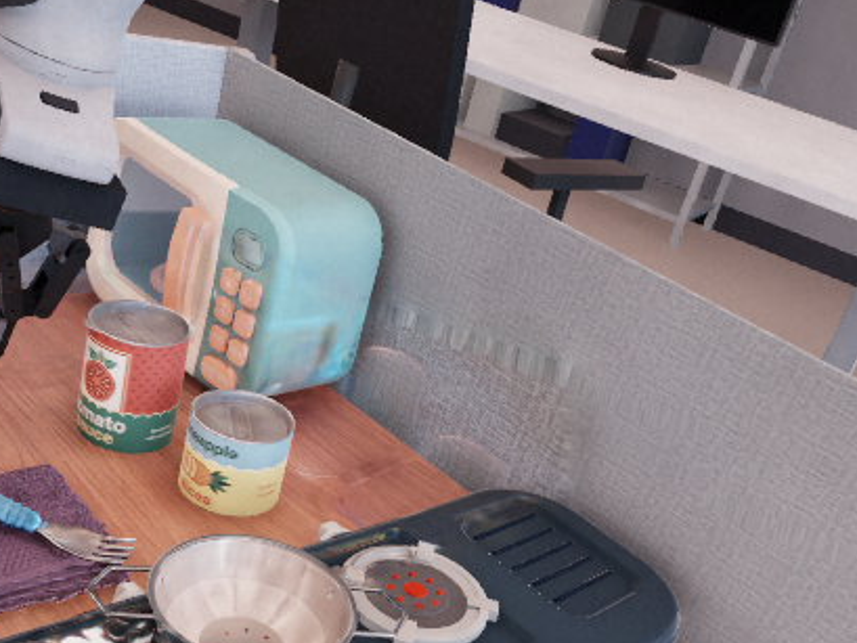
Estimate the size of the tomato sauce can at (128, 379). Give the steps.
Actual size ≈ 10.3 cm
Edges: (116, 452), (142, 301)
Apparent size = √((142 - 116)² + (452 - 301)²) = 153 px
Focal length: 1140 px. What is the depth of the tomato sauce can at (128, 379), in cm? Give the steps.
Depth = focal length × actual size / apparent size = 1140 × 10.3 / 153 = 76.7 cm
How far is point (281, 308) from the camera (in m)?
0.779
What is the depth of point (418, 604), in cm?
59.9
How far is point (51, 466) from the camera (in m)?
0.689
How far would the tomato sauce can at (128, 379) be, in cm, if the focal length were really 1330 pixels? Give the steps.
Depth = focal length × actual size / apparent size = 1330 × 10.3 / 153 = 89.5 cm
